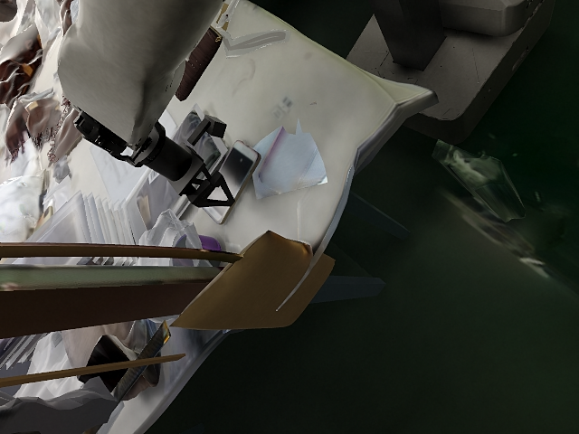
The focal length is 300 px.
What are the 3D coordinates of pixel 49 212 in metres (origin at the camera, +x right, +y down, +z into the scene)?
(-0.874, -0.015, 1.076)

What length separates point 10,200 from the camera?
1.097 meters

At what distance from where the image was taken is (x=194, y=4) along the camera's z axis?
21.3cm

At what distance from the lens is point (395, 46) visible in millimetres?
927

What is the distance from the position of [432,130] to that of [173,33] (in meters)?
0.995

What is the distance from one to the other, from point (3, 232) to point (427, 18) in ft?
5.257

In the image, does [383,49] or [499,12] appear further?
[383,49]

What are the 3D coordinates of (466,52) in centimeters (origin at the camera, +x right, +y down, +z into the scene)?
(53.8, -50.0, 90.0)

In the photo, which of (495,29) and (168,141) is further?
(495,29)

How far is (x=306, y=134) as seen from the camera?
0.509 m

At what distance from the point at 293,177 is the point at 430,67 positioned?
0.759 meters

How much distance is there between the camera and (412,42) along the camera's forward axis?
2.807ft

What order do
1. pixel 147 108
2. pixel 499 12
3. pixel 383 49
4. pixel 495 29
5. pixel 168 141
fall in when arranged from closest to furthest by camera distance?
pixel 147 108, pixel 168 141, pixel 499 12, pixel 495 29, pixel 383 49

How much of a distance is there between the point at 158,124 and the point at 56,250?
264 mm

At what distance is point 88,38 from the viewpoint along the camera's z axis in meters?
0.257

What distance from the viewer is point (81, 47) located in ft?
0.872

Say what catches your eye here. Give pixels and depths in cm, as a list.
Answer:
- light blue sheet (290,153): 52.0 cm
- flat brown panel (259,264): 37.5 cm

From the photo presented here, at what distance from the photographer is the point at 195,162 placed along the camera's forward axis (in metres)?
0.481
